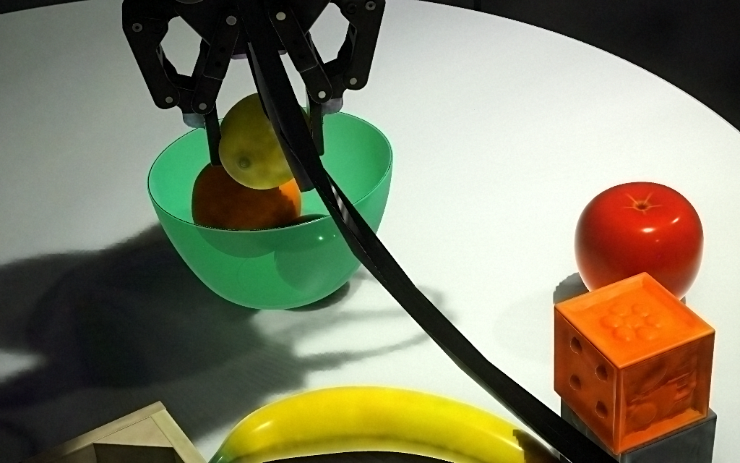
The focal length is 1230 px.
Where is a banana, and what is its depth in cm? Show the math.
Location: (481, 440)
Edges: (384, 387), (384, 451)
Span in the image = 451 − 387 = 64 px
True span ≈ 3.3 cm
Distance from the camera = focal length × true span / span in the image = 1230 × 3.3 / 64 = 63.4 cm
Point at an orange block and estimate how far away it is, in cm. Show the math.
Location: (625, 372)
Edges: (604, 286), (665, 434)
Span in the image = √((665 − 604)² + (434 − 286)²) = 160 px
True span ≈ 7.5 cm
Distance from the camera = focal length × true span / span in the image = 1230 × 7.5 / 160 = 57.7 cm
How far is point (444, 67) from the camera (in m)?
1.048
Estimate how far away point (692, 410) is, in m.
0.580
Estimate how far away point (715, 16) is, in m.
1.966
